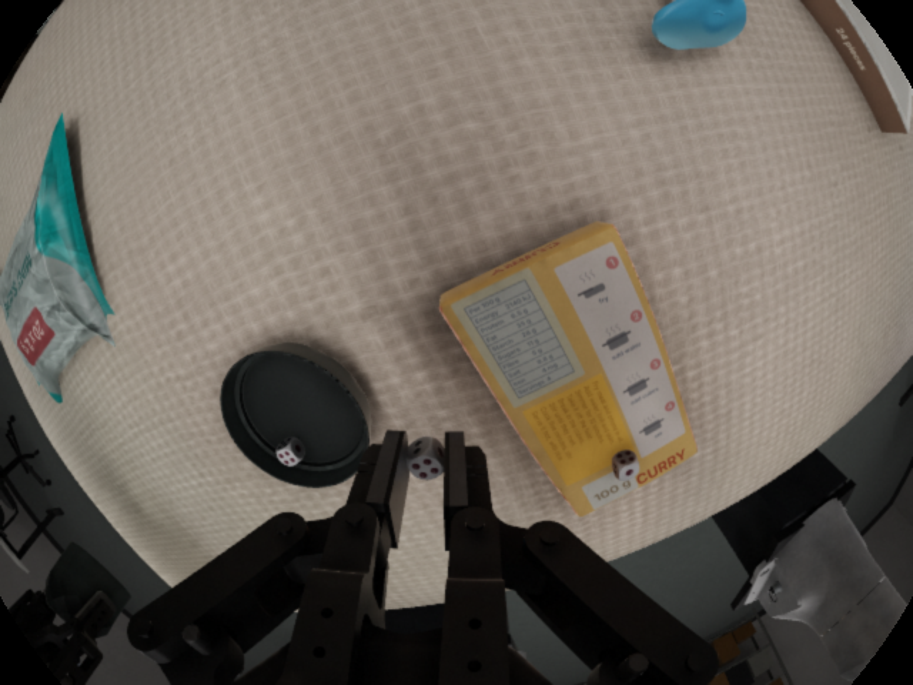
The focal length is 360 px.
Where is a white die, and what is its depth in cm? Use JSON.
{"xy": [421, 457], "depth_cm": 12.0}
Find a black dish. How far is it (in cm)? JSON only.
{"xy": [293, 381], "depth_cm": 16.6}
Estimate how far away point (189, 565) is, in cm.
25.7
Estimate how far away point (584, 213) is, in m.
0.14
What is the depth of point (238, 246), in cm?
14.5
